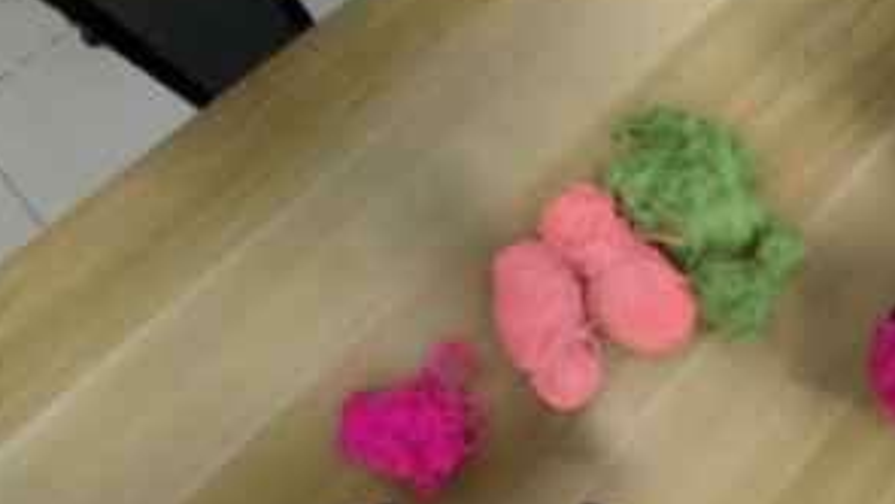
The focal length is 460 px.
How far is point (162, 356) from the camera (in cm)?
26.4
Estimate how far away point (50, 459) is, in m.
0.25
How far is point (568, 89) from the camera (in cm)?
31.1
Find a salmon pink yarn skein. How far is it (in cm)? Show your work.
Position in the image: (538, 292)
Opposite edges: (510, 246), (581, 403)
Size in pixels = sqrt((581 - 510)^2 + (403 - 246)^2) = 172 px
Physical size ≈ 8.6 cm
Distance = focal length * physical size / size in pixels = 460 * 8.6 / 172 = 23.0 cm
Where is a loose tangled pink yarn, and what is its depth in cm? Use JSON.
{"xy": [408, 441], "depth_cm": 22.7}
